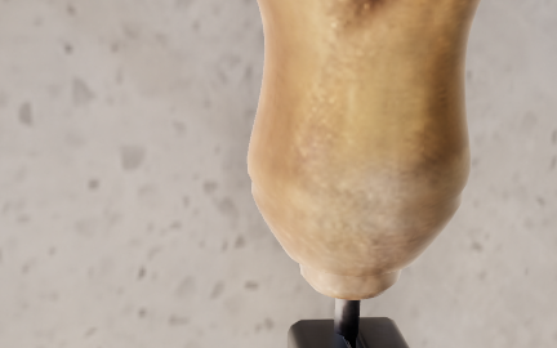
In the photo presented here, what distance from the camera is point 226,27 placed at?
0.190 metres

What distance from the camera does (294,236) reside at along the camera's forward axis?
0.480 ft

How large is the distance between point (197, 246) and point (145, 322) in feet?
0.054

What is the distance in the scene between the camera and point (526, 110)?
217 millimetres

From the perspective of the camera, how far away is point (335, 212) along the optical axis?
0.462 feet

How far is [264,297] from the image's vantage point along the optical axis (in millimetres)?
204

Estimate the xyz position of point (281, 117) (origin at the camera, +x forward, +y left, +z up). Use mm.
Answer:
(143, 0, 7)

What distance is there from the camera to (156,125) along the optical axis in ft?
0.620

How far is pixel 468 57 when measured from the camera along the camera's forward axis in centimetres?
21.0

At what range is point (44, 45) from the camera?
0.179m

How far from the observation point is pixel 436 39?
0.137 metres

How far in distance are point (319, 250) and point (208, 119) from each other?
0.175 feet

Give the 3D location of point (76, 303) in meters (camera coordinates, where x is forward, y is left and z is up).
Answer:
(0.190, 0.035, -0.022)

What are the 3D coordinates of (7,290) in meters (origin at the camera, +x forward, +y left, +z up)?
(0.185, 0.046, -0.020)
